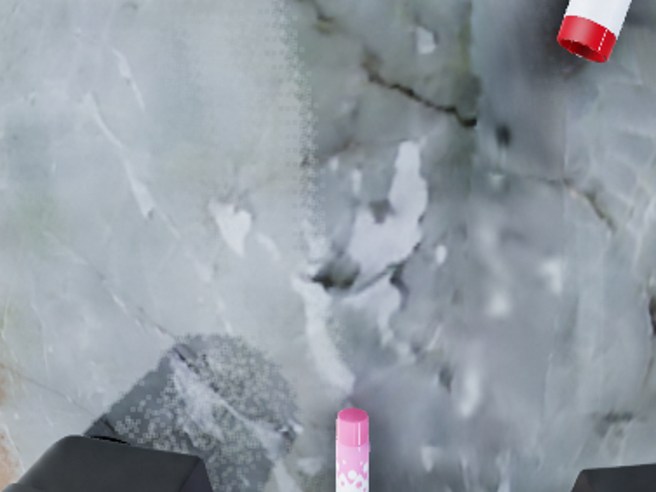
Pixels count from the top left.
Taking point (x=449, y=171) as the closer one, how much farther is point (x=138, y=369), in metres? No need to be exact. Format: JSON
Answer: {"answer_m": 0.04}
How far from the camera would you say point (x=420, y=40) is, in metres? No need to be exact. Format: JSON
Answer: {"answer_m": 0.11}
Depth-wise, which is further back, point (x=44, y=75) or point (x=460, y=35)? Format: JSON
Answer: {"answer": "point (x=44, y=75)"}
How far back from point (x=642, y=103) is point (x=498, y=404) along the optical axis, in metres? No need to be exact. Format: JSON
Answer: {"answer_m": 0.03}
